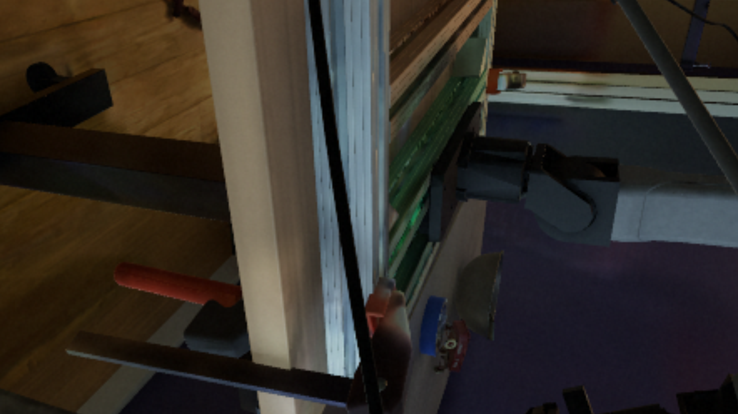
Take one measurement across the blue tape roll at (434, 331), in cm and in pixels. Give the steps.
Physical size ≈ 9.3 cm
Edges: (427, 355), (439, 297)
Apparent size = √((439 − 427)² + (355 − 297)²) = 59 px
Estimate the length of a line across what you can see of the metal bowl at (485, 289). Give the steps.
Physical size ≈ 16.2 cm
Edges: (471, 330), (484, 253)
Apparent size = √((484 − 471)² + (330 − 253)²) = 78 px
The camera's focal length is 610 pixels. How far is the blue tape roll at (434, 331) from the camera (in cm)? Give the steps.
Distance from the camera = focal length × physical size / apparent size = 610 × 9.3 / 59 = 96.2 cm
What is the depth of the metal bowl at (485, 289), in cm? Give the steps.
Distance from the camera = focal length × physical size / apparent size = 610 × 16.2 / 78 = 126.7 cm
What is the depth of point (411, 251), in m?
0.56
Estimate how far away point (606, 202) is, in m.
0.54
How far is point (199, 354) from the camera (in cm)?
41.8
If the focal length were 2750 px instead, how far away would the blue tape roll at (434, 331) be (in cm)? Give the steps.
Distance from the camera = focal length × physical size / apparent size = 2750 × 9.3 / 59 = 433.5 cm
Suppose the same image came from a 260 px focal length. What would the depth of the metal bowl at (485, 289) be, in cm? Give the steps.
Distance from the camera = focal length × physical size / apparent size = 260 × 16.2 / 78 = 54.0 cm
